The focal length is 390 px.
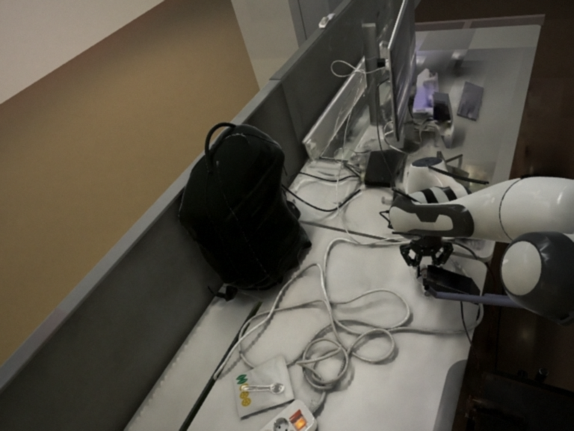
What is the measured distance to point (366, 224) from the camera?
134.6 centimetres

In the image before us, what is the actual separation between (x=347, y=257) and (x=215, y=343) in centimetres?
49.2

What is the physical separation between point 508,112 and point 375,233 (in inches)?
32.14

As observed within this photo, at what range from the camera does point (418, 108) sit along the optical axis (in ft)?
5.13

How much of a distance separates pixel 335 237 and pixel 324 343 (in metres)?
0.39

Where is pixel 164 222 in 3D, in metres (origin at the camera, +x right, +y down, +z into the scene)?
(-0.331, 0.019, 1.048)

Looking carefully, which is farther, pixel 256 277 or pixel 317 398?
pixel 256 277

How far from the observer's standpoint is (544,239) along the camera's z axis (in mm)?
463

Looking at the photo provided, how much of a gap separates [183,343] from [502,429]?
86.1 centimetres

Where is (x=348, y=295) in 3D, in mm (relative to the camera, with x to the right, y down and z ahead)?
(185, 242, 1164)

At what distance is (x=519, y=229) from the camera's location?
576 mm

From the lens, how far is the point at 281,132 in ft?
4.82

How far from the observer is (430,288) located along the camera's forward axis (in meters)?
0.76

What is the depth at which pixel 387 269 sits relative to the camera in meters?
1.20

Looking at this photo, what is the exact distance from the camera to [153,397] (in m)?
1.09

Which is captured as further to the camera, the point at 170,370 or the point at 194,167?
the point at 170,370

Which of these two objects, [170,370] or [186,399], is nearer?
[186,399]
